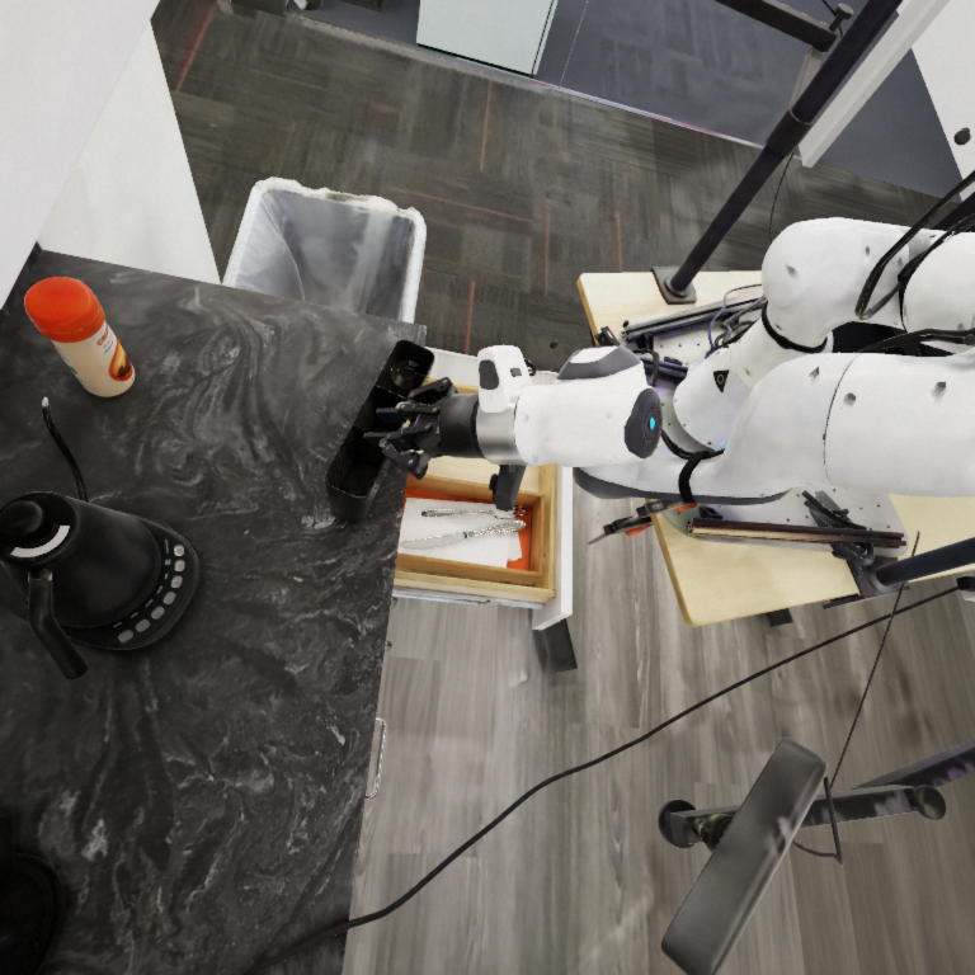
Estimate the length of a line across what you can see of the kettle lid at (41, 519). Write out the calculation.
True span ≈ 7.8 cm
Endpoints: (41, 491), (41, 567)
Apparent span = 567 − 491 = 76 px
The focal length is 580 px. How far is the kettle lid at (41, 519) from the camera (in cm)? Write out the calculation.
Depth = focal length × true span / apparent span = 580 × 7.8 / 76 = 59.5 cm
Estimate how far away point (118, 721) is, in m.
0.686
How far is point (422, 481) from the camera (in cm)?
101.1
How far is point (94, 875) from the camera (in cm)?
62.8
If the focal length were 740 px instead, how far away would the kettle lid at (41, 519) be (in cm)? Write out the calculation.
Depth = focal length × true span / apparent span = 740 × 7.8 / 76 = 75.9 cm
